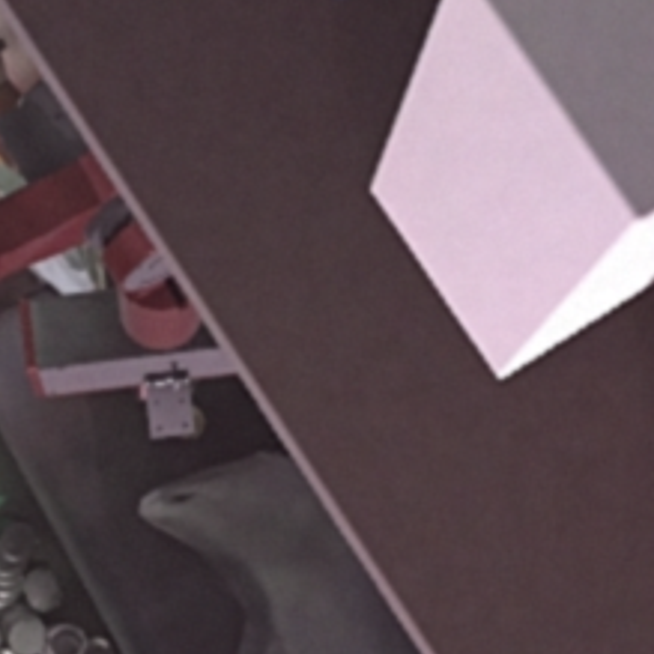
quick check: the surface at (x=344, y=97) or the surface at (x=117, y=524) closer to cam?
=> The surface at (x=344, y=97).
How far from the camera would you say the surface at (x=207, y=249) is?
=> Roughly 56.0cm.
Distance between the surface at (x=344, y=97) and the surface at (x=539, y=485) please
=> Roughly 14.8cm.
What's the straight distance from the surface at (x=401, y=473) over to the surface at (x=353, y=264)?
=> Roughly 7.3cm.
Find the depth of the surface at (x=539, y=485).
=> Roughly 55.1cm.
